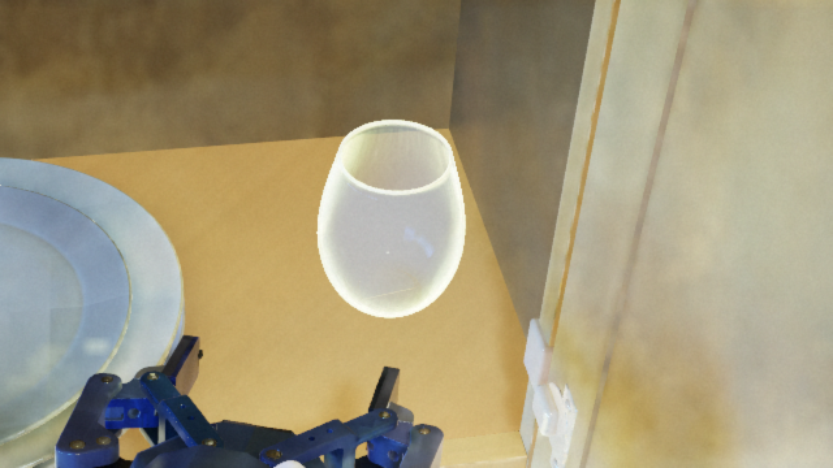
Input: Quick check: width of the clear drinking glass at column 383, row 243, in centimeters?
Output: 8.6
